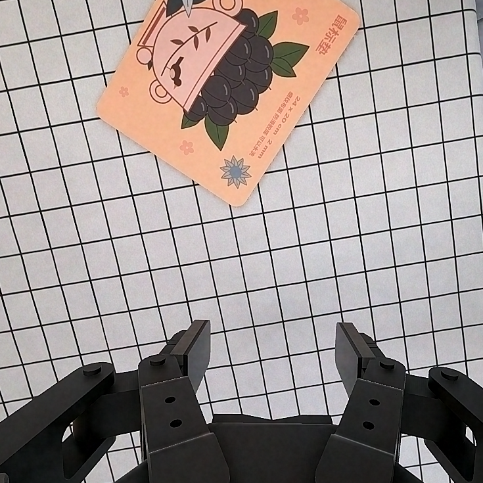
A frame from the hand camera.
From the tips of the fingers, how far forward along the approach axis is the orange mousepad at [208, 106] in centimeters?
Answer: 23.0 cm.
I'm aiming for the orange mousepad: left or right from here?
Answer: Left.
Would the point at [236, 336] remain out ahead of the end effector after it moves 10 cm forward?
Answer: Yep.
What distance separates the point at [71, 362] from the camera in centimeters?
Answer: 39.7 cm.
Which way to the point at [236, 336] from the tool tip, left or right?
Answer: Left.
What left-right shift would put the TCP in line with the point at [71, 362] in centimeters?
Answer: Left by 26.4 cm.
